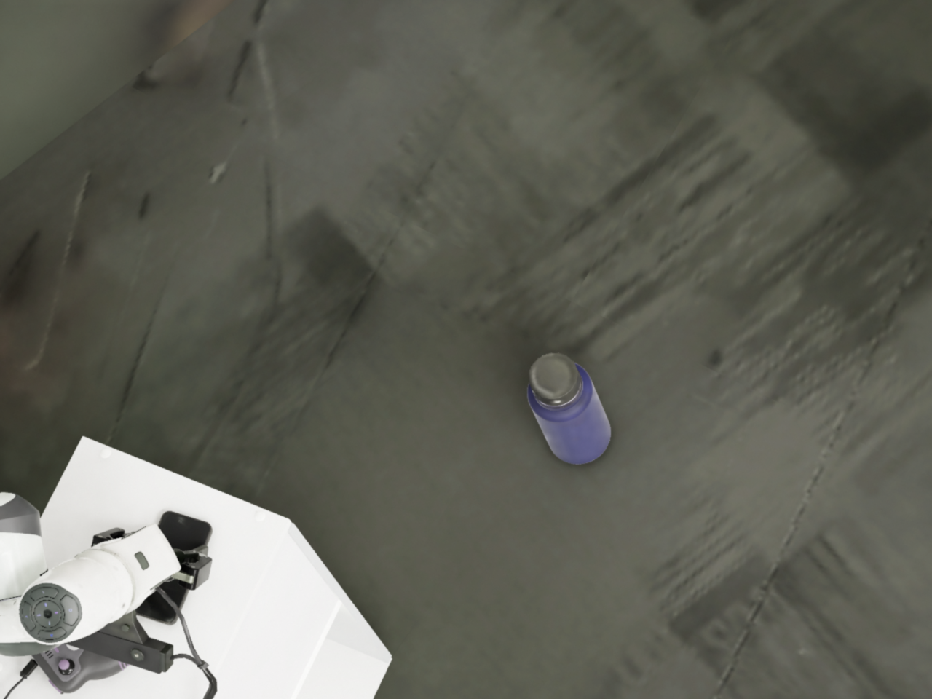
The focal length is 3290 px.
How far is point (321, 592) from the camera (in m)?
4.21
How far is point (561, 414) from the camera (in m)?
4.46
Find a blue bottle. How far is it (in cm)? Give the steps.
Position in the image: (579, 433)
Edge pixels: (537, 421), (597, 395)
Size in pixels = √((597 − 537)² + (421 − 395)²) = 65 px
Actual size ≈ 9.0 cm
Depth = focal length × actual size ÷ size in pixels = 3290 × 9.0 ÷ 65 = 455.5 cm
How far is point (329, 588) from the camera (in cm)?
423.8
